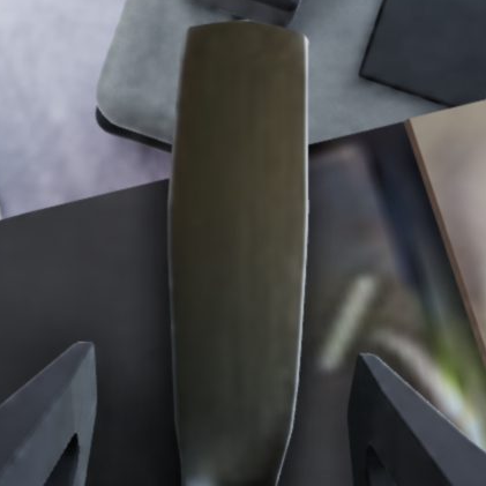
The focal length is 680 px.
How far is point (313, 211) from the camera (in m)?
0.14
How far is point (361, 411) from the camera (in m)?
0.11
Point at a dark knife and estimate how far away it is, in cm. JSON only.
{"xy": [234, 323], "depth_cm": 11.8}
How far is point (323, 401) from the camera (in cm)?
13.5
